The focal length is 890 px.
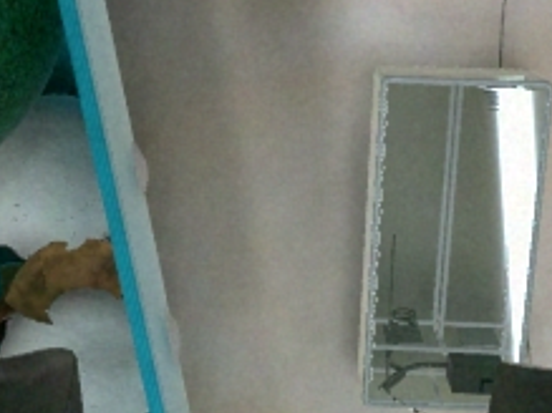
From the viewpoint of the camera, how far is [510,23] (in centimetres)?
18.3

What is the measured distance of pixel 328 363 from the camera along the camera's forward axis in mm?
203

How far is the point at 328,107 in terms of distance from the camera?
0.611ft

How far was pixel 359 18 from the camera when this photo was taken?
181 mm

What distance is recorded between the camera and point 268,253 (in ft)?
0.640

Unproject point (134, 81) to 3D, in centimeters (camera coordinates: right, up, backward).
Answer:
(-2.9, 2.6, -18.3)

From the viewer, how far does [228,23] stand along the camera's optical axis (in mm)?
180

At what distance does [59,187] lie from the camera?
0.158 meters

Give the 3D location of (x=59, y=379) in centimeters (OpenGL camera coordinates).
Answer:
(-2.0, -1.6, -8.3)

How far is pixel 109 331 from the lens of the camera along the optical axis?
0.170m

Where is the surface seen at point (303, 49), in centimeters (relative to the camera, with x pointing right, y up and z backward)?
(0.6, 3.3, -18.3)

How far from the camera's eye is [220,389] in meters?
0.204
